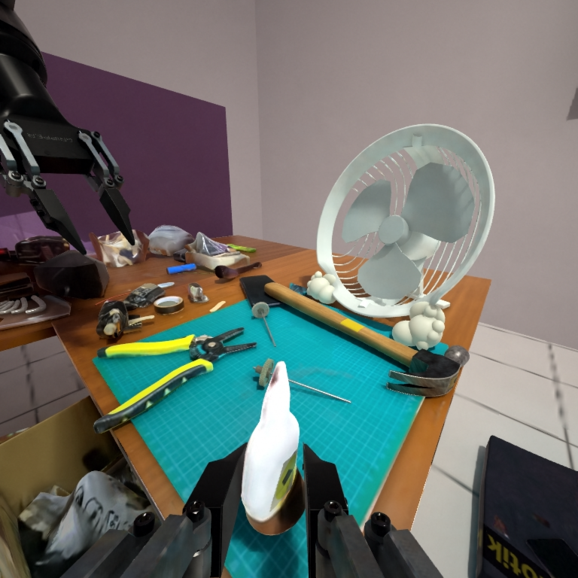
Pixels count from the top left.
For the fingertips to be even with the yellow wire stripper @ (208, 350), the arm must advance 14.9 cm.
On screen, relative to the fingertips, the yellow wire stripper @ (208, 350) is higher.
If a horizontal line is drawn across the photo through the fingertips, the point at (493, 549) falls below it.
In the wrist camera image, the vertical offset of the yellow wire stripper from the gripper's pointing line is 3.5 cm up.
